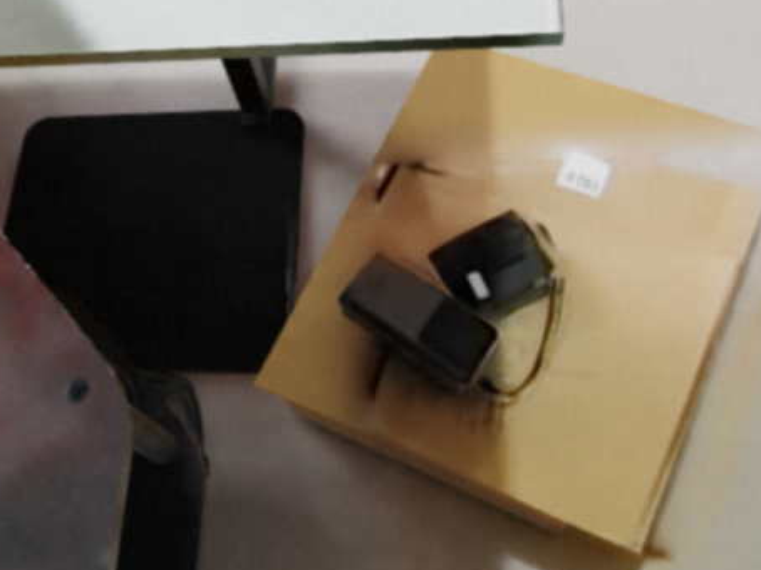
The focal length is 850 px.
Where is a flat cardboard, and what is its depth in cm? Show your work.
Location: (607, 170)
Endpoints: (356, 192), (713, 345)
Apparent size = √((713 − 356)² + (345 − 192)²) = 388 px
Physical size ≈ 34.2 cm
Distance = focal length × physical size / apparent size = 850 × 34.2 / 388 = 74.9 cm
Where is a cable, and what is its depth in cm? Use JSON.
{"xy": [490, 384], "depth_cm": 71.6}
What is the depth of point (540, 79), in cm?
84.7
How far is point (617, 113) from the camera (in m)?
0.820
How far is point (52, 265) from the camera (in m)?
0.926
